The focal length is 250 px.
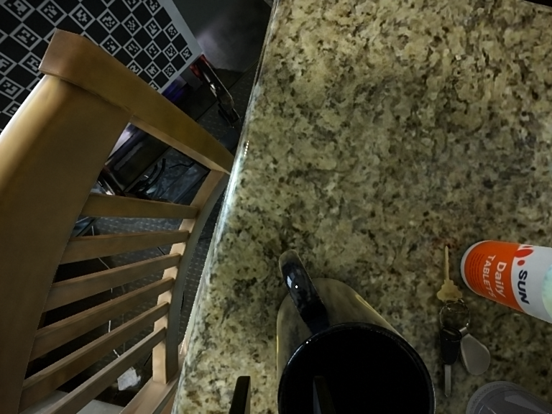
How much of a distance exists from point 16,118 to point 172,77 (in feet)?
0.989

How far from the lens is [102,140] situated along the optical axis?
20.8 centimetres

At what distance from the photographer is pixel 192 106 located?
0.460 m

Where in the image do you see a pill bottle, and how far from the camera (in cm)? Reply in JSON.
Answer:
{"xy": [526, 272], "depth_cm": 17.0}

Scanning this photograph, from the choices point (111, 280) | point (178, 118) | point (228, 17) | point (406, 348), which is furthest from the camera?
point (228, 17)

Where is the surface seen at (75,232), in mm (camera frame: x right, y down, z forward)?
(-359, 46, 451)

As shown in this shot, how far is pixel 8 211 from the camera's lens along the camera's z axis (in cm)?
17.4

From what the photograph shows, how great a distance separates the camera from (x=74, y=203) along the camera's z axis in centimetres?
21.1

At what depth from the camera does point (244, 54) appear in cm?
46.3

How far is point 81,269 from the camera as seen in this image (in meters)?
1.192

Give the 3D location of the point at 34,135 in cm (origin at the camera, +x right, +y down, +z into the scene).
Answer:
(-16.3, -4.8, 17.0)

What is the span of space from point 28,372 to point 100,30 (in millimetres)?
1458

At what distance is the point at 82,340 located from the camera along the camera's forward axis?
1183 millimetres

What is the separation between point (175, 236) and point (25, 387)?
0.231m

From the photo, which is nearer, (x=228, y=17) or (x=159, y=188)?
(x=228, y=17)

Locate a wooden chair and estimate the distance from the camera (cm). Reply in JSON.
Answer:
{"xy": [48, 157], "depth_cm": 18.1}

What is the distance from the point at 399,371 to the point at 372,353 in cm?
4.1

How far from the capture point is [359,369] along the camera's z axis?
205mm
